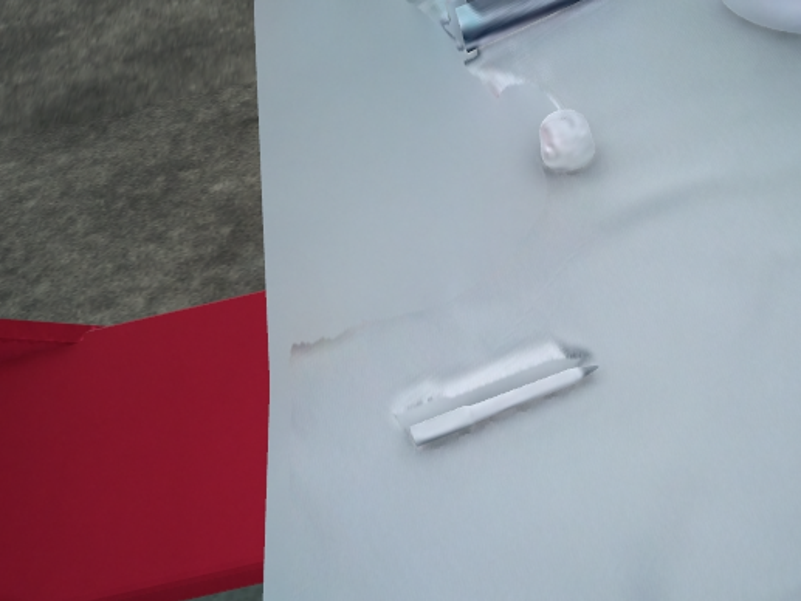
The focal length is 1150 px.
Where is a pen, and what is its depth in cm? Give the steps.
Location: (522, 397)
Edge pixels: (412, 437), (597, 366)
Apparent size = sqrt((597 - 412)**2 + (437 - 366)**2) = 198 px
Actual size ~ 13.9 cm
Depth = focal length * actual size / apparent size = 1150 * 13.9 / 198 = 80.7 cm
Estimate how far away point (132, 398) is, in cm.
120.6
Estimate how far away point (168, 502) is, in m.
1.097
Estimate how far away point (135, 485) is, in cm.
112.0
